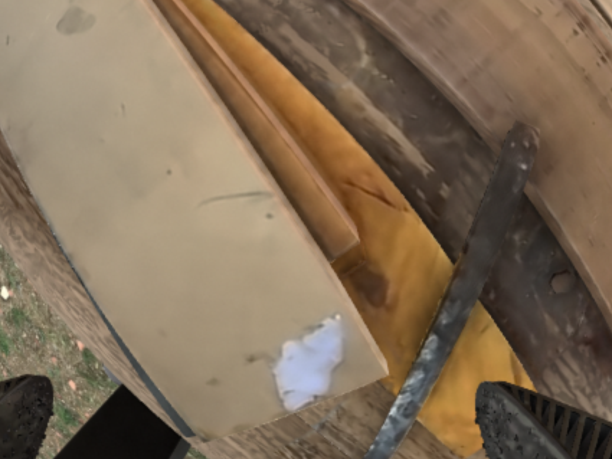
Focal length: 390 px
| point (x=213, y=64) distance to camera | 116 mm |
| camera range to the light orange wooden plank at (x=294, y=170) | 121 mm |
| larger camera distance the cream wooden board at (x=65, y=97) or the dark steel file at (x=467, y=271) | The dark steel file |
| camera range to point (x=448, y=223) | 166 mm |
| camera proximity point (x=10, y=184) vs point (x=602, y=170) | Point (x=602, y=170) |
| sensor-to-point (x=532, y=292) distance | 168 mm |
